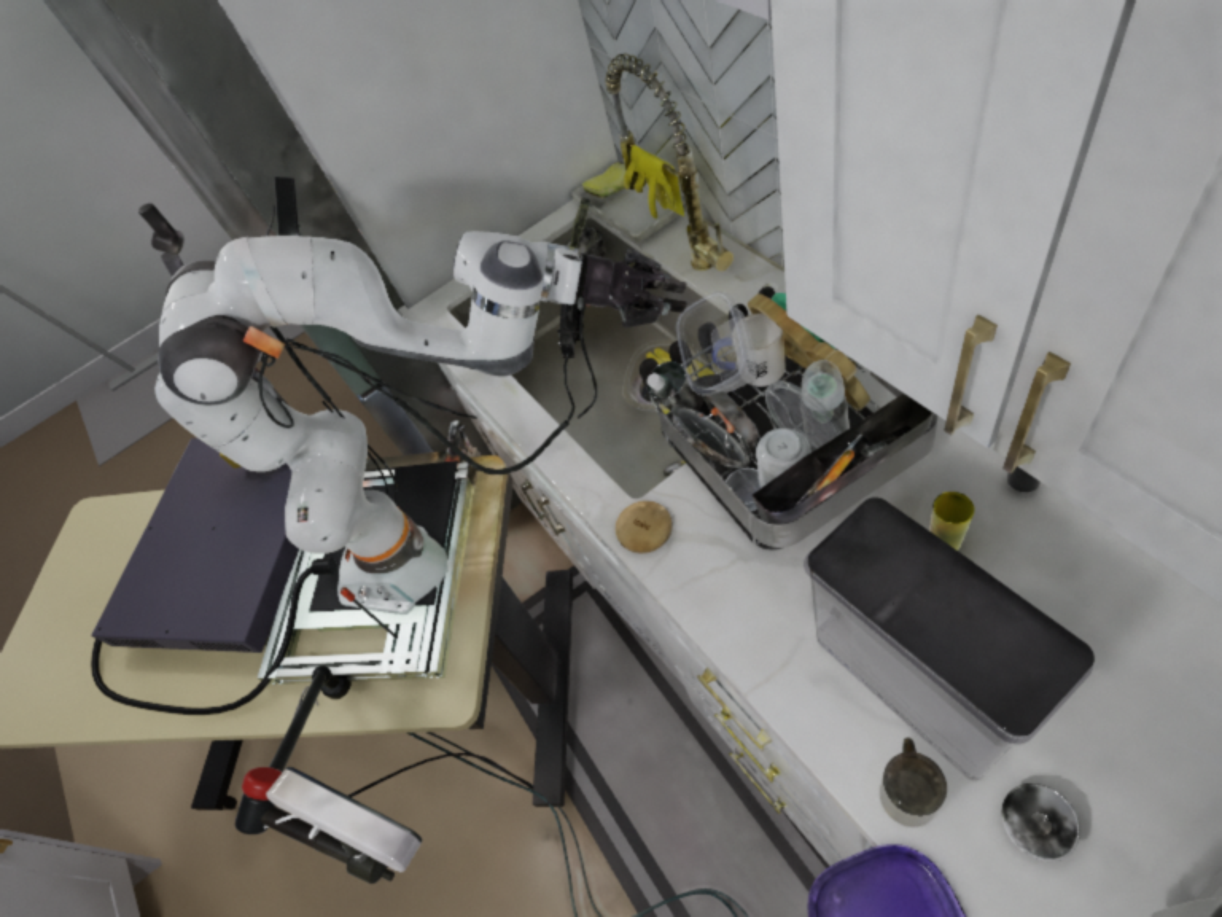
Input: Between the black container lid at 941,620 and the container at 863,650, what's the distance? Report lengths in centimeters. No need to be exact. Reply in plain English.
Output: From the black container lid at 941,620 to the container at 863,650 it is 15 cm.
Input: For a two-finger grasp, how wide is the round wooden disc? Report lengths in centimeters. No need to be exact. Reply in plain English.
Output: From the image, the width of the round wooden disc is estimated at 10 cm.
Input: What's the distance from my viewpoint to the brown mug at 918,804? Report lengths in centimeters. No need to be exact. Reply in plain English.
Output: The distance from the camera to the brown mug at 918,804 comes out to 88 cm.
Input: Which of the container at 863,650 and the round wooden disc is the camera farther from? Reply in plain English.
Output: When the container at 863,650 and the round wooden disc are compared by camera distance, the farther is the round wooden disc.
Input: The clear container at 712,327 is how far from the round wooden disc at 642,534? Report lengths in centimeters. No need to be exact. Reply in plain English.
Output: In the real scene, the round wooden disc at 642,534 and the clear container at 712,327 are separated by 37 cm, point to point.
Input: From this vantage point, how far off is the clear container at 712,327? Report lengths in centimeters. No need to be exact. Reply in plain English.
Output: The z-distance from the camera to the clear container at 712,327 is 127 cm.
